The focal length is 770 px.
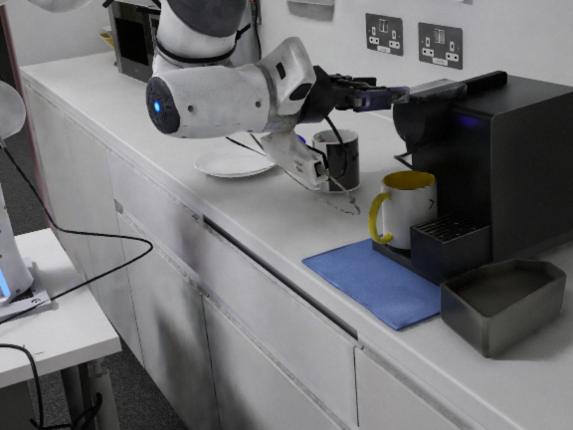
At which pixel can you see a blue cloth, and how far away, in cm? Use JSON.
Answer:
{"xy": [341, 269], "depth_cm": 114.4}

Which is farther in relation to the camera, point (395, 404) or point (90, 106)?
point (90, 106)

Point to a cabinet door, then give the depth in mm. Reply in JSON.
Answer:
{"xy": [164, 345], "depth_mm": 2051}

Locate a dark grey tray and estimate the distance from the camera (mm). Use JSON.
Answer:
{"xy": [477, 304], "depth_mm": 947}

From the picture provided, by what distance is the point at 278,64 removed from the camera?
0.938m

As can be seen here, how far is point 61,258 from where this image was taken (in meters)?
1.637

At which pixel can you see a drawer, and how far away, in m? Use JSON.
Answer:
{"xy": [330, 367], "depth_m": 1.167}

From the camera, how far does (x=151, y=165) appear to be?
1.716m

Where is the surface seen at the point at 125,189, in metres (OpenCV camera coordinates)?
(-0.414, -0.065, 1.987)

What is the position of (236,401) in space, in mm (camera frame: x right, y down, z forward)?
(-106, 395, 1628)

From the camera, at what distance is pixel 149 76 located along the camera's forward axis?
237.6 centimetres

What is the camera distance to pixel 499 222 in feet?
3.514

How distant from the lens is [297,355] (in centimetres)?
126.8

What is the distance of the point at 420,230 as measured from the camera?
107.6 centimetres

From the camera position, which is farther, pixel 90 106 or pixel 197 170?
pixel 90 106

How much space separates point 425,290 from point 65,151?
179.8 cm

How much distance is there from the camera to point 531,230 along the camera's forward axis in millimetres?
1112

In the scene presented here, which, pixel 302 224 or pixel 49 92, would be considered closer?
pixel 302 224

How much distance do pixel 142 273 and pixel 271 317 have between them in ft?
2.662

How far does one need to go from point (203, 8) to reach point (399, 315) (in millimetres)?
460

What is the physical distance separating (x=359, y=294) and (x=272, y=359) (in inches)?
15.66
